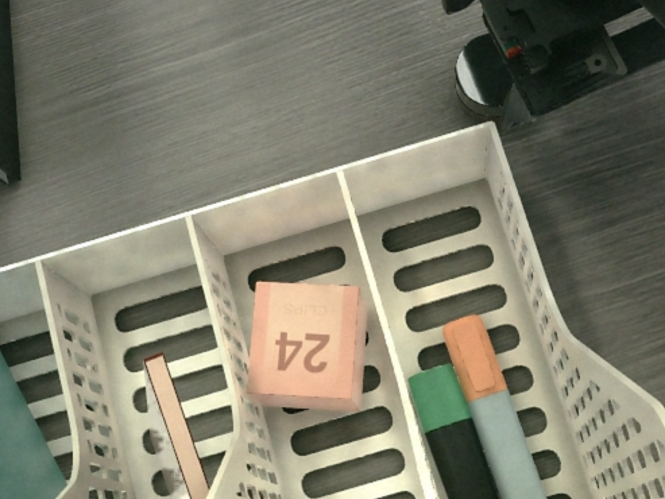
Prompt: As seen in the photo, which lies farther from the camera: the thin rectangular slab at (174,443) or the small pink box at (324,368)?
Response: The small pink box.

Prompt: How much more distant from the viewpoint is point (645,278) than point (78,461) (centimetres)?
Response: Approx. 9.5 cm.

Prompt: What depth would a depth sensor at the camera report for point (354,250) (centimetres)?
Response: Approx. 69.6 cm.

Prompt: What is the direct line distance between the white file organizer at (119,275) and the thin rectangular slab at (174,443) (centimetres)?
Response: Approx. 20.2 cm.

Prompt: How far is the white file organizer at (119,275) from me, looking through this camera (centimetres)?
Response: Approx. 68.5 cm.

Prompt: distance from point (354,250) to the small pink box at (324,368) (centimetres)?
Response: Approx. 9.7 cm.

